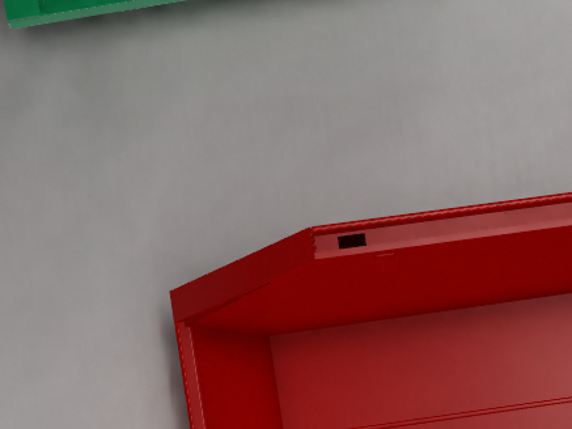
From the viewpoint of this photo, pixel (333, 97) is 117.6 centimeters away.
From the viewpoint of this photo, the red bin at (526, 385) is 115.2 centimeters away.
Straight-line distance, pixel (436, 331) to the red bin at (526, 385): 2.9 centimeters.
